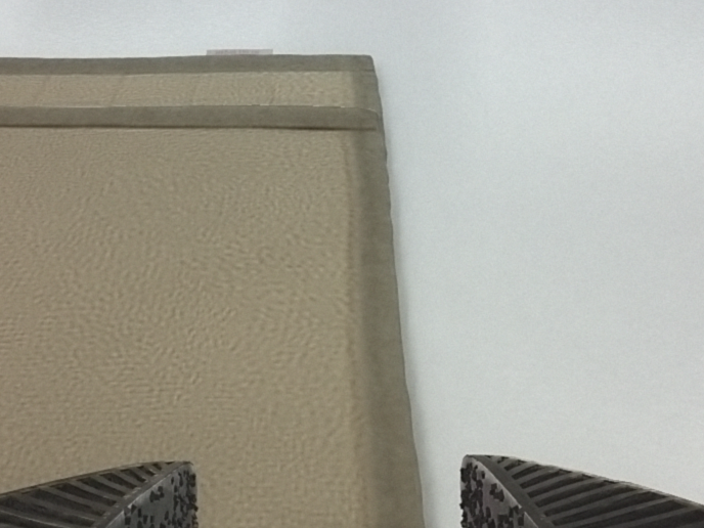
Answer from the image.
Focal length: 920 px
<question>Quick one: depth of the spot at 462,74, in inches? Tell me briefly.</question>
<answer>Close to 14.5 inches.</answer>
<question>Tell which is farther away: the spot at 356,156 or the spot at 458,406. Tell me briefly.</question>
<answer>It would be the spot at 356,156.</answer>
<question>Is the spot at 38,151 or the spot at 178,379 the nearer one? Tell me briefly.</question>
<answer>Closer: the spot at 178,379</answer>
